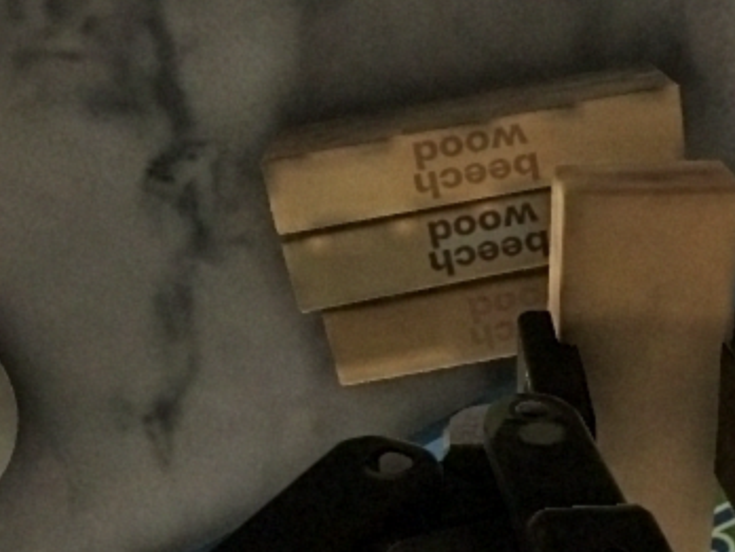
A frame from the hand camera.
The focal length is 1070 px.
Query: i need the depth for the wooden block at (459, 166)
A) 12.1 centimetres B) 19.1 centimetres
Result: B
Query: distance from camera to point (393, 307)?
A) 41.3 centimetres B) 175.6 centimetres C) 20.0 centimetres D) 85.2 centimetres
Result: C
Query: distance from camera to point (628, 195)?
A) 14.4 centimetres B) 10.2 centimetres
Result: A
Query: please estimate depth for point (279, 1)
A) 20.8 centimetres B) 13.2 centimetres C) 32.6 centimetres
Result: A
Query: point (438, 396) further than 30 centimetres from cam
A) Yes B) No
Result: B
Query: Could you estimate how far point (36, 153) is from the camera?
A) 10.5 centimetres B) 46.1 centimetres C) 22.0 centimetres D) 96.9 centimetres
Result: C
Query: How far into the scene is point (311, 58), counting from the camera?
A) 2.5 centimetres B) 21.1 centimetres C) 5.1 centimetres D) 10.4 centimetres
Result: B
